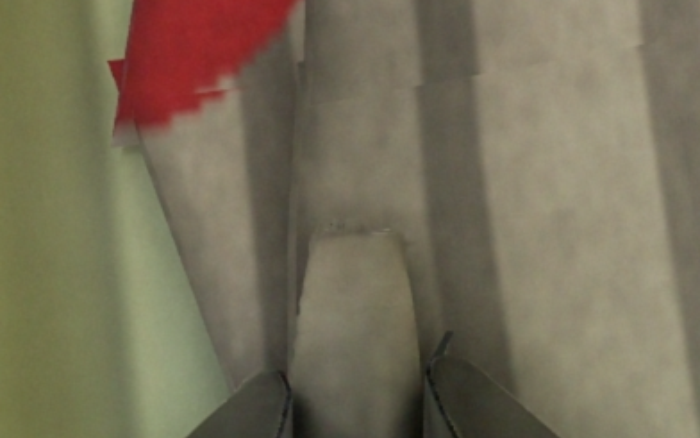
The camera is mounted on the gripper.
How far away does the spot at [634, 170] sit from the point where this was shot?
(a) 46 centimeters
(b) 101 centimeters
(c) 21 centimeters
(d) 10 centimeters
(d) 10 centimeters
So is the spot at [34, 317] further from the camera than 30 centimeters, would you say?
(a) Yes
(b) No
(b) No
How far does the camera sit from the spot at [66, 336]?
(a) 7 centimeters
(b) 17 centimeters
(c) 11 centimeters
(c) 11 centimeters
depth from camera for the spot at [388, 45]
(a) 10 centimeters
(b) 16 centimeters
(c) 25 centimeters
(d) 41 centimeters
(a) 10 centimeters
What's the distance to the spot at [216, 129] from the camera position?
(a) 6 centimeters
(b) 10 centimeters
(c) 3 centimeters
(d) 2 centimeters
(b) 10 centimeters
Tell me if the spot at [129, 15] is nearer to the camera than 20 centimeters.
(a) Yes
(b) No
(a) Yes
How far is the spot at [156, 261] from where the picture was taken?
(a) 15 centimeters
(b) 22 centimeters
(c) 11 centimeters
(c) 11 centimeters
